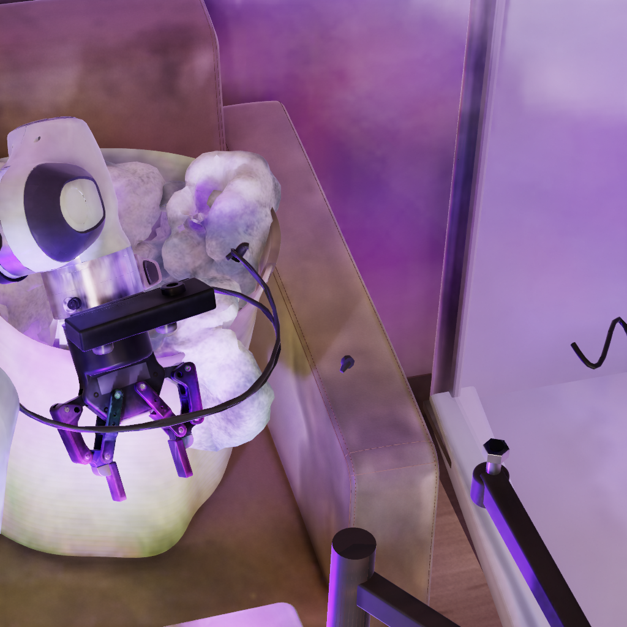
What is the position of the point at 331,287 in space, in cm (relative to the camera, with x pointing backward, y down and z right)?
(-248.4, -3.0, 2.1)

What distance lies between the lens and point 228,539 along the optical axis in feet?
8.184

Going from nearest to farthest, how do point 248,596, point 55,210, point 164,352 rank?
point 55,210 → point 164,352 → point 248,596

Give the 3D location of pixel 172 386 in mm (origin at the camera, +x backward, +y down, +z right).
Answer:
(-2248, 77, -149)

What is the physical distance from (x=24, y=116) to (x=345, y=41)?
19.24 inches

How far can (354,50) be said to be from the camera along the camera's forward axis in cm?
284.7

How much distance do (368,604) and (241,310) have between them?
0.711 metres

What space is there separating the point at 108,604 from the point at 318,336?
0.387 metres

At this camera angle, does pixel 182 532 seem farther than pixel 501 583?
No

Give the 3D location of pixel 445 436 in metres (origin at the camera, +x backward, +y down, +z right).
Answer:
(-3.233, 0.187, 0.201)

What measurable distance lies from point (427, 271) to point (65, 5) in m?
0.762

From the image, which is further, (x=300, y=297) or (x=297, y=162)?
(x=297, y=162)

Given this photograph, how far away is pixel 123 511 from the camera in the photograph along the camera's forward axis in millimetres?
2374

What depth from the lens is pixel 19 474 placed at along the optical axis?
2.359 m

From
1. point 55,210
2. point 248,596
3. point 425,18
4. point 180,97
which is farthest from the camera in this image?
point 425,18

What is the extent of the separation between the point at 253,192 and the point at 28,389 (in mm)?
345

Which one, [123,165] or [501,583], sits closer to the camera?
[123,165]

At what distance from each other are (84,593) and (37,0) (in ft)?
2.458

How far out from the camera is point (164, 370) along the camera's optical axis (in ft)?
6.506

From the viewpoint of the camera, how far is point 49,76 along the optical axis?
2565 millimetres

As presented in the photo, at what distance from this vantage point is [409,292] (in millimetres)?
3159

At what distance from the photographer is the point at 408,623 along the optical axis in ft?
5.289

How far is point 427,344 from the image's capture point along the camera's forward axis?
3.237 m
